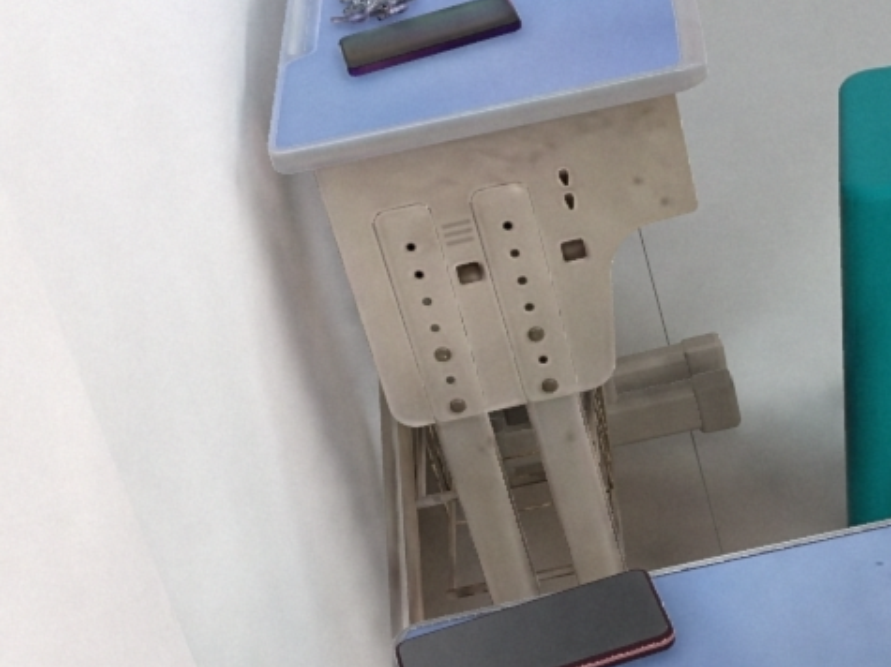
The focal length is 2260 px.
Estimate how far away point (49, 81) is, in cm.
139.7
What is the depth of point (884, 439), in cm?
248.4
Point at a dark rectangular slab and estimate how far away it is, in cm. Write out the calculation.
Position in the image: (391, 51)
Edge pixels: (343, 58), (515, 9)
Size in pixels = √((515 - 343)² + (58 - 9)²) = 179 px
True size ≈ 16.7 cm
Depth = focal length · true size / size in pixels = 2260 · 16.7 / 179 = 210.8 cm
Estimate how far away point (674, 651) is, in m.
1.350
